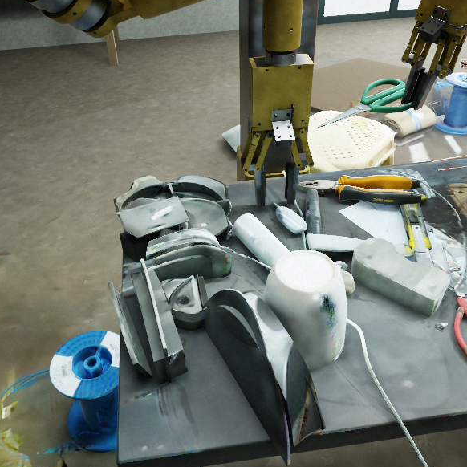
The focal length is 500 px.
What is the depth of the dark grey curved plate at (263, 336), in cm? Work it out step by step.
Real span ~ 17.4 cm
Opposite edges: (221, 290), (309, 435)
Span in the image = sqrt((309 - 221)**2 + (435 - 290)**2) = 170 px
Depth = focal length * real span / span in the image = 500 * 17.4 / 170 = 51.2 cm
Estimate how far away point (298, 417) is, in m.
0.49
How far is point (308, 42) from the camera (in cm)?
102.6
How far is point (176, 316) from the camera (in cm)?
60.9
